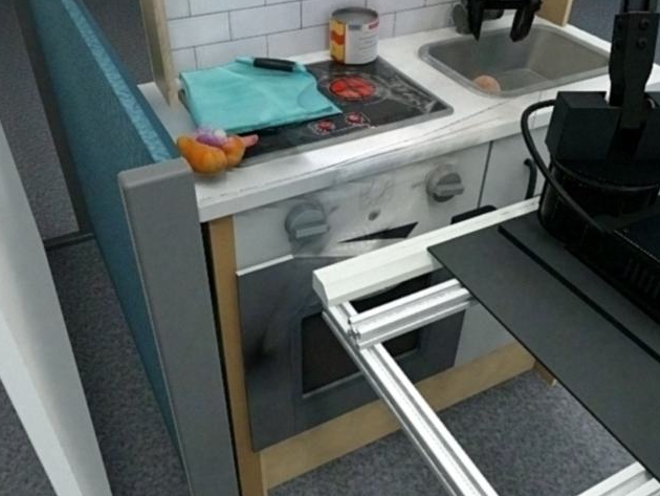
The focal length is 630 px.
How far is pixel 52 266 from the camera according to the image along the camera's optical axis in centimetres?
148.3

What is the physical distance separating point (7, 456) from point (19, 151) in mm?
1077

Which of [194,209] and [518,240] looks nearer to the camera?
[194,209]

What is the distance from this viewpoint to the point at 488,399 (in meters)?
1.21

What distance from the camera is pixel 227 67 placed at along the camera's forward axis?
775 mm

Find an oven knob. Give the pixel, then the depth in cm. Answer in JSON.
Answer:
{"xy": [449, 178], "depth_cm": 72.3}

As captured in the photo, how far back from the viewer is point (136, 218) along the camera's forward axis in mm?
393

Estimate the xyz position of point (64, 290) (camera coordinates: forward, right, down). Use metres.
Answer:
(1.421, -0.597, 0.097)

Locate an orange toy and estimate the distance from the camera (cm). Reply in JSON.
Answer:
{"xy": [214, 155], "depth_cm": 58.5}

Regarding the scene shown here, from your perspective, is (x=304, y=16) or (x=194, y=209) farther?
(x=304, y=16)

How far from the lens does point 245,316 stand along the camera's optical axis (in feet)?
2.31

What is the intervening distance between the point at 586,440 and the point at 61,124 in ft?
4.04

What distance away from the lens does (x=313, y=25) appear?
0.85 metres

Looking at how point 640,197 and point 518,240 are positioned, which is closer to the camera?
point 640,197

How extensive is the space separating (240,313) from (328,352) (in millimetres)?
174

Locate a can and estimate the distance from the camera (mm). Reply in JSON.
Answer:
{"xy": [349, 24], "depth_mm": 793}

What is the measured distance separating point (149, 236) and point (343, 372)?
0.52 meters

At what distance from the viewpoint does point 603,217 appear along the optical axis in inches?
20.64

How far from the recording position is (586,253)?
1.757 feet

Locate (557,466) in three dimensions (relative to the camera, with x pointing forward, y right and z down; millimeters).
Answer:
(1102, 396, 379)

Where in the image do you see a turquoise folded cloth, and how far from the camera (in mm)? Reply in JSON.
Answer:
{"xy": [231, 101], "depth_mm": 717}
